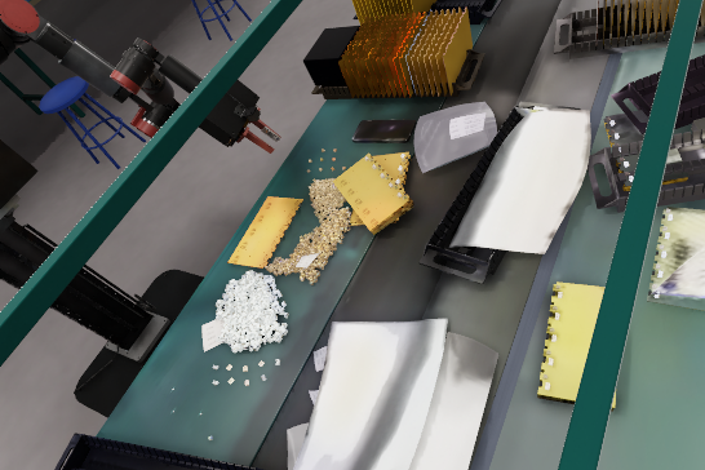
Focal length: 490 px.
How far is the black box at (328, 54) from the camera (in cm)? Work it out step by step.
Real size ≈ 16.6 cm
Edges: (322, 85), (335, 27)
Size in the image = sqrt((335 - 322)^2 + (85 - 27)^2) = 59 px
Depth = focal length * real size / size in the image = 490 * 16.6 / 59 = 137.9 cm
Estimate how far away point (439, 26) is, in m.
1.20
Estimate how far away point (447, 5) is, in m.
1.44
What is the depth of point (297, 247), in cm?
107.5
